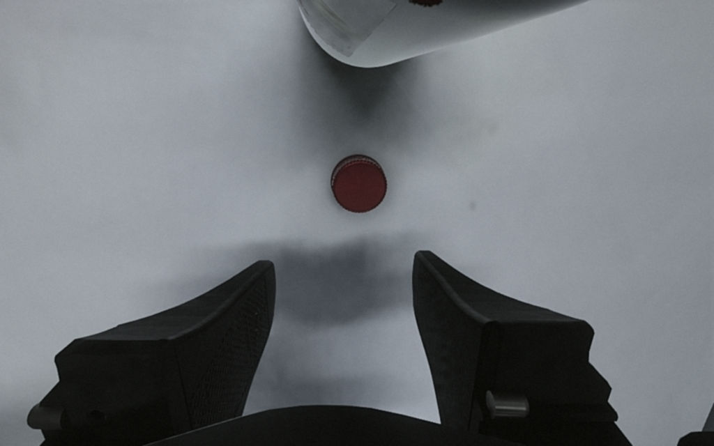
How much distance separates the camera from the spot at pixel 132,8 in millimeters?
156
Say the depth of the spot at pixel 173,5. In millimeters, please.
157
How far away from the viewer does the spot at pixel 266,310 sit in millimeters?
119
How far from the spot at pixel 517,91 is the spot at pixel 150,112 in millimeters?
189
